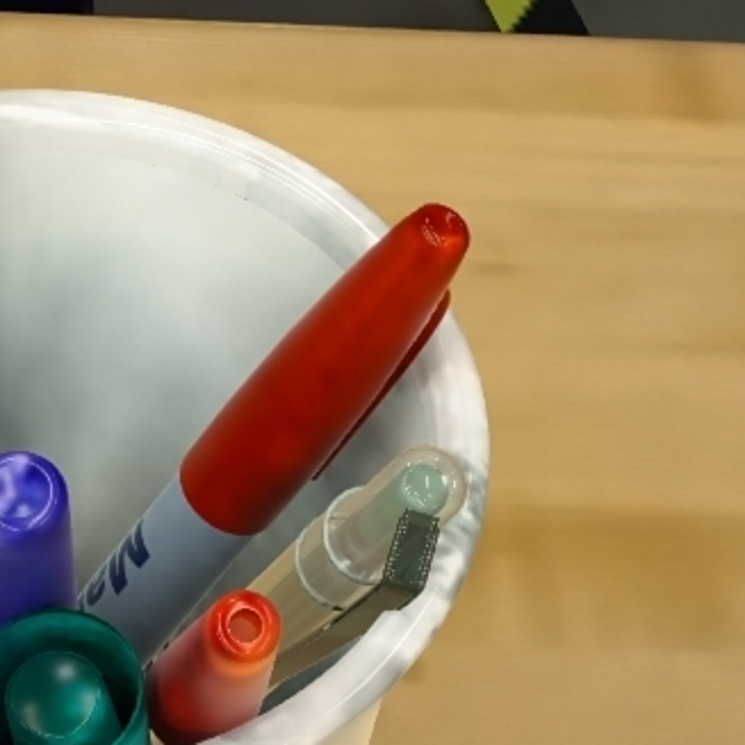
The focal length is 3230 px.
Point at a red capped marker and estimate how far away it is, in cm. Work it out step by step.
Location: (140, 591)
Endpoints: (123, 537), (200, 602)
Span in the image = sqrt((200 - 123)^2 + (602 - 537)^2) = 101 px
Actual span ≈ 1.1 cm
Distance = focal length * actual span / span in the image = 3230 * 1.1 / 101 = 35.2 cm
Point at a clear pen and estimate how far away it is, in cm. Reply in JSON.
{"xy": [322, 584], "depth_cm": 32.2}
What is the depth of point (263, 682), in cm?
28.7
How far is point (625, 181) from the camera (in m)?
0.524
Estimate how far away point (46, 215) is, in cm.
35.8
